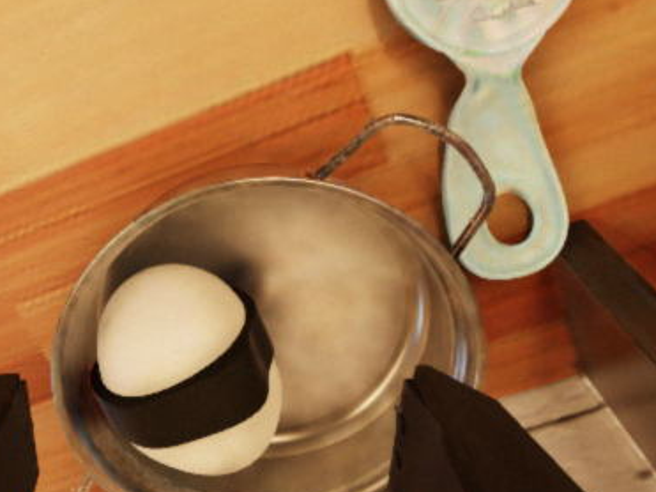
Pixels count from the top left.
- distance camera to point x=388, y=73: 16.7cm
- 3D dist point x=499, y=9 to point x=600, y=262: 6.7cm
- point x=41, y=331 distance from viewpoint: 18.5cm
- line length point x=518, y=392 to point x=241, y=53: 12.0cm
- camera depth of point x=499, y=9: 13.5cm
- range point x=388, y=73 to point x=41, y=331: 11.1cm
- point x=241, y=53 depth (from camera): 16.1cm
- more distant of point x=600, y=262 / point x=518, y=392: Point x=518, y=392
